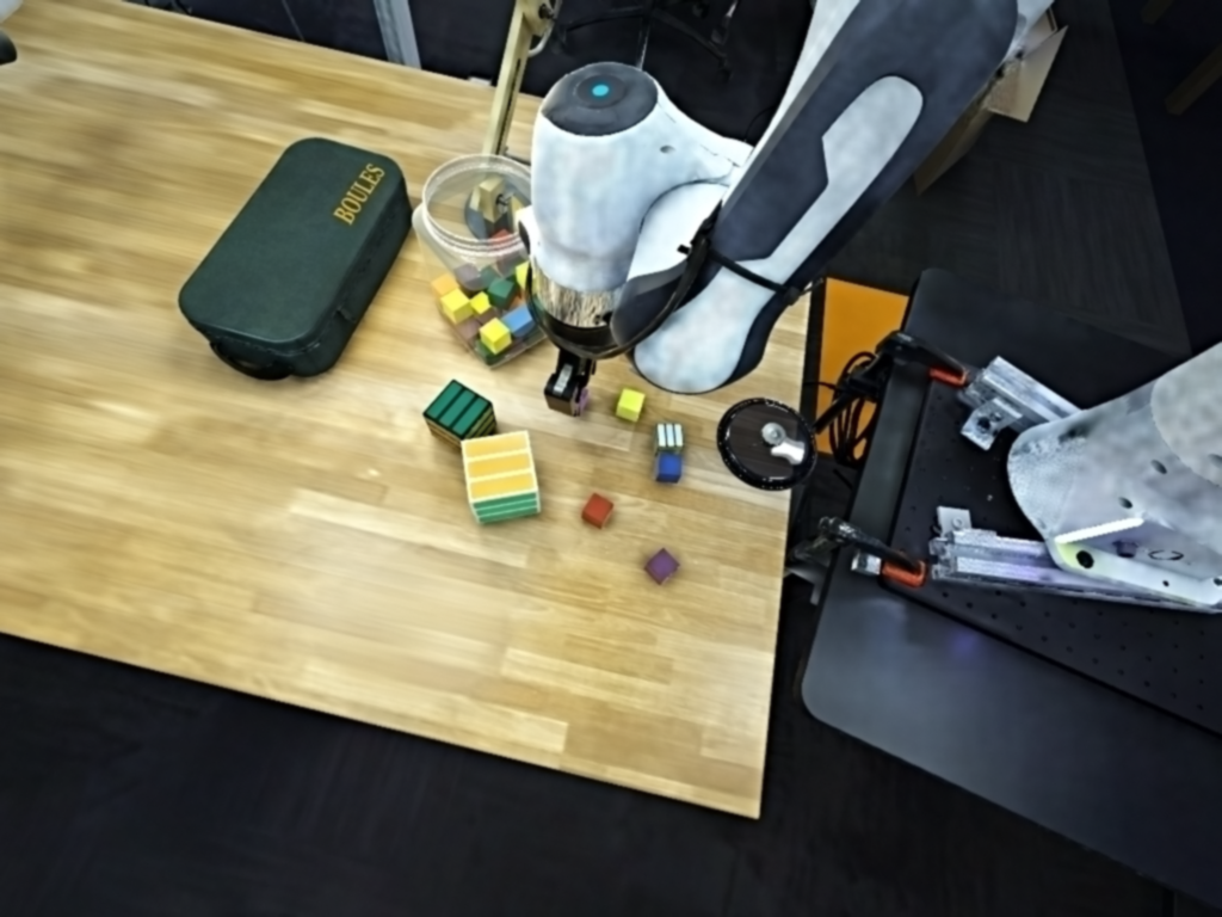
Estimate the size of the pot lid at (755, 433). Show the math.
Physical size ≈ 12.3 cm
Edges: (730, 407), (803, 481)
Size in pixels = sqrt((803 - 730)^2 + (481 - 407)^2) = 104 px
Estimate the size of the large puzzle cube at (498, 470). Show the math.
Physical size ≈ 9.3 cm
Edges: (493, 435), (507, 518)
Size in pixels = sqrt((507 - 493)^2 + (518 - 435)^2) = 84 px
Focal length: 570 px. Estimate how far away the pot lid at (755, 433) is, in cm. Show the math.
Depth = focal length * physical size / size in pixels = 570 * 12.3 / 104 = 67.4 cm
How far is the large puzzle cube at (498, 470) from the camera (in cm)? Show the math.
Depth = focal length * physical size / size in pixels = 570 * 9.3 / 84 = 63.1 cm
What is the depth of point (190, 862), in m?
1.077
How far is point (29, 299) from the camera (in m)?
0.691
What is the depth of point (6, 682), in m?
1.169
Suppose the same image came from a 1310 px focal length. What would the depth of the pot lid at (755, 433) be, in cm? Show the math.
Depth = focal length * physical size / size in pixels = 1310 * 12.3 / 104 = 154.9 cm
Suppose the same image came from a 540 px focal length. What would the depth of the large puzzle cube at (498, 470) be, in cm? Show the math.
Depth = focal length * physical size / size in pixels = 540 * 9.3 / 84 = 59.8 cm
